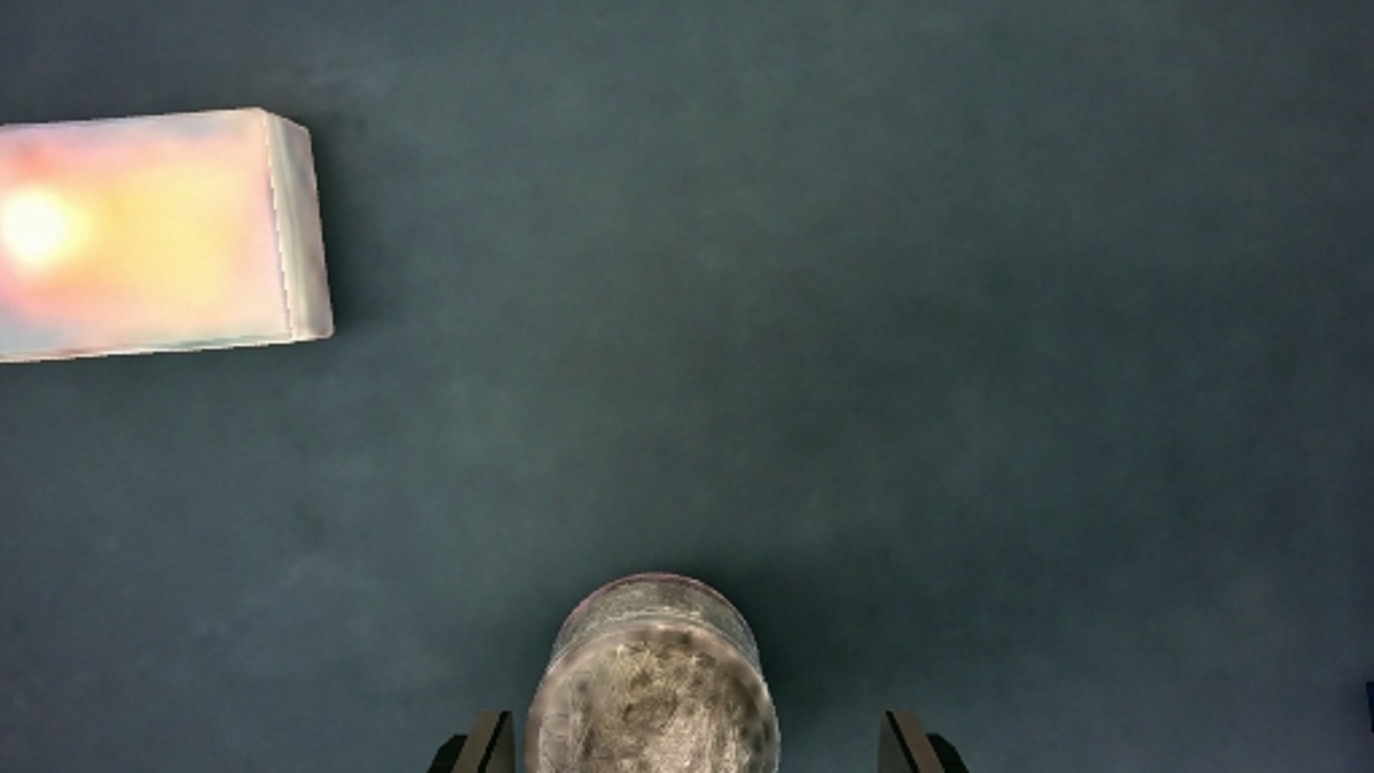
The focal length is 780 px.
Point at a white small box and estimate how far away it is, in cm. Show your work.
Pixel: (170, 261)
Endpoints: (151, 115), (167, 351)
Span in pixels = √((167 - 151)² + (351 - 115)²) = 237 px
True span ≈ 5.2 cm
Depth = focal length × true span / span in pixels = 780 × 5.2 / 237 = 17.1 cm
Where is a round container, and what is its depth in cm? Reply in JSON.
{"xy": [637, 599], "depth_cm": 19.6}
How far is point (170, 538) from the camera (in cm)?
20.9
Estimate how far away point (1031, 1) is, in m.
0.20
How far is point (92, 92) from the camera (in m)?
0.19
